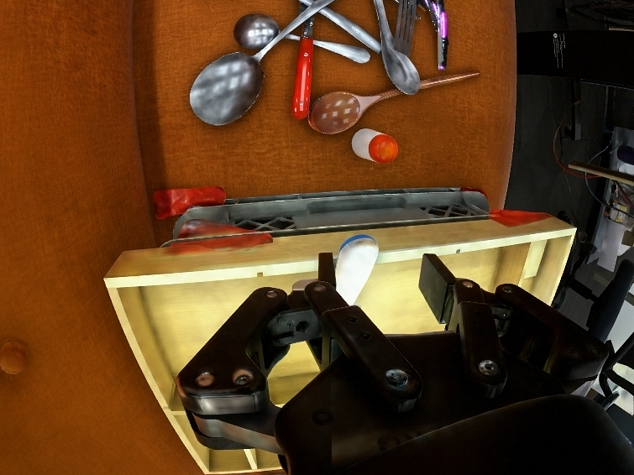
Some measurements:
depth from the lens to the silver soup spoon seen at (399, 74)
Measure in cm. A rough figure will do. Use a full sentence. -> The silver soup spoon seen at (399, 74) lies at roughly 30 cm from the camera.
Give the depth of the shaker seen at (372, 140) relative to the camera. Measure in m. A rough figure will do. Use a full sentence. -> From the lens, the shaker seen at (372, 140) is about 0.28 m away.
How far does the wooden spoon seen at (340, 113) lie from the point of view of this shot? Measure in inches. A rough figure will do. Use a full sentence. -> Along the camera's viewing axis, the wooden spoon seen at (340, 113) is 12 in out.
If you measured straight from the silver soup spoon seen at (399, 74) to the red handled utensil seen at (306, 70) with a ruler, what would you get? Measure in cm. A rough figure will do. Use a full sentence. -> The distance from the silver soup spoon seen at (399, 74) to the red handled utensil seen at (306, 70) is 11 cm.
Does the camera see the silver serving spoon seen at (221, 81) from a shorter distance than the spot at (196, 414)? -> no
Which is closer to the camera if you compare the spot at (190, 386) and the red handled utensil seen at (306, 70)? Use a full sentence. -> Of the spot at (190, 386) and the red handled utensil seen at (306, 70), the lower depth value goes to the spot at (190, 386).
